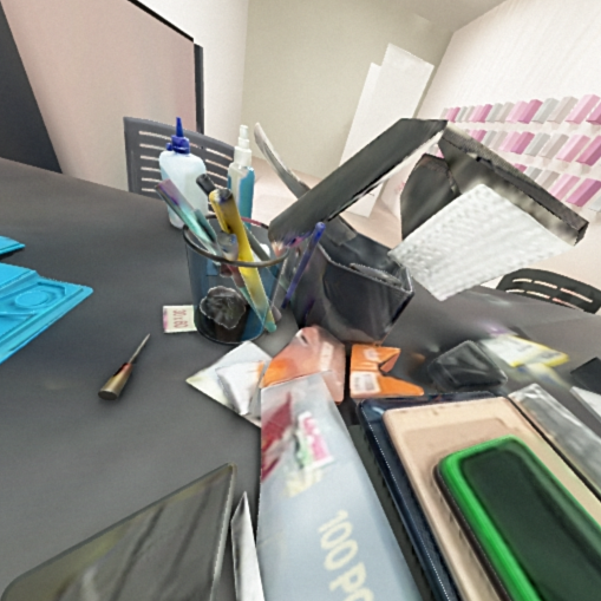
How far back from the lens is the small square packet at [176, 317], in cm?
23.9 centimeters
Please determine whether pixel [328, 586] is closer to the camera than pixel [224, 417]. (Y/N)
Y
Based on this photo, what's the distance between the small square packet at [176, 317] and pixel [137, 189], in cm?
95.1 centimeters
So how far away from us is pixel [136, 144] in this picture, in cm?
87.4 centimeters
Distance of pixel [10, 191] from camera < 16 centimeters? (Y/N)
N
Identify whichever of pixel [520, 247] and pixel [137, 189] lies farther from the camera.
Pixel [137, 189]
